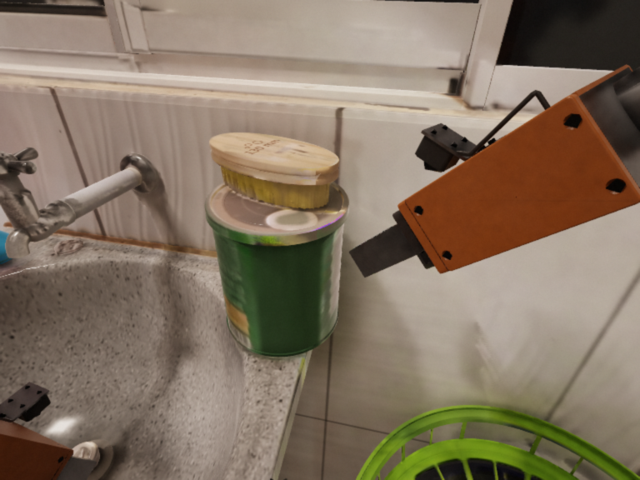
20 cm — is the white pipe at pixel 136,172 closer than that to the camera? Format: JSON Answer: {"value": false}
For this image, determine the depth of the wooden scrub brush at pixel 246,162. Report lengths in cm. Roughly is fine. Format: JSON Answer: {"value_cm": 30}
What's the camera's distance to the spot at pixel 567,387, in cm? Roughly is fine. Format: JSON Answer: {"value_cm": 50}
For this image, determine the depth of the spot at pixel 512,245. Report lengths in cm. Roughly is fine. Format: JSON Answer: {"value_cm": 15}
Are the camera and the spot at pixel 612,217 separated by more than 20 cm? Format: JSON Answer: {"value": true}
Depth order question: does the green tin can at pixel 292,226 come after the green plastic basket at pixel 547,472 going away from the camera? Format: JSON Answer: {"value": false}
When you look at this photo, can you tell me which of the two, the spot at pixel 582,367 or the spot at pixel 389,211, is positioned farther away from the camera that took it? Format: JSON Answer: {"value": "spot at pixel 582,367"}
